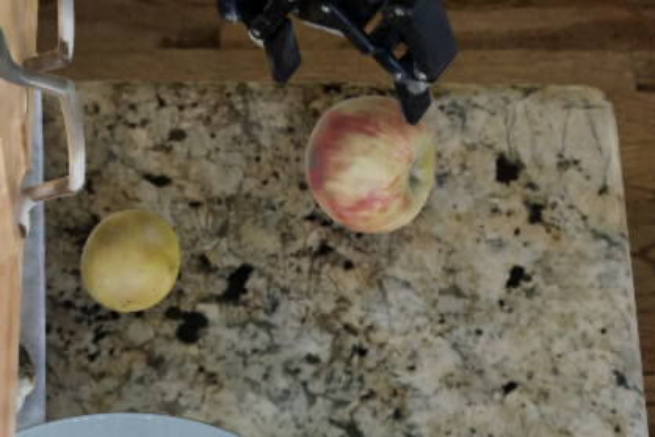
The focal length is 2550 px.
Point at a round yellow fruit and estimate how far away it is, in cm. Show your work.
Position in the image: (135, 260)
Endpoints: (130, 209), (130, 311)
Apparent size = 311 - 209 = 102 px
Physical size ≈ 6.1 cm
Depth = focal length × physical size / apparent size = 2550 × 6.1 / 102 = 152.5 cm
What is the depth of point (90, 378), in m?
1.51
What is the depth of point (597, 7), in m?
2.83
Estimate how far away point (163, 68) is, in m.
2.75
